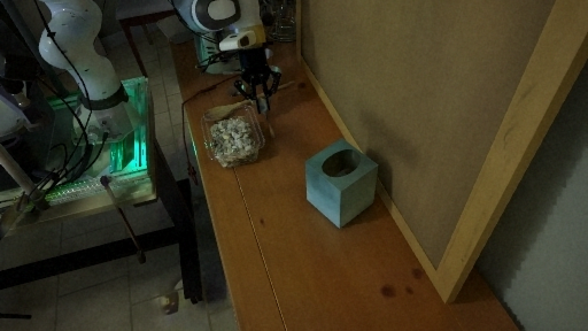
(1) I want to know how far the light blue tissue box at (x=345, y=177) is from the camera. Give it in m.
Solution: 0.885 m
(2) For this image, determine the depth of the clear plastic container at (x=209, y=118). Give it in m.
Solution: 1.155 m
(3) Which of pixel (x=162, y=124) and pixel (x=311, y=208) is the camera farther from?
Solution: pixel (x=162, y=124)
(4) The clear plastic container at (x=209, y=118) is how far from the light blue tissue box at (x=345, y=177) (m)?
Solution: 0.455 m
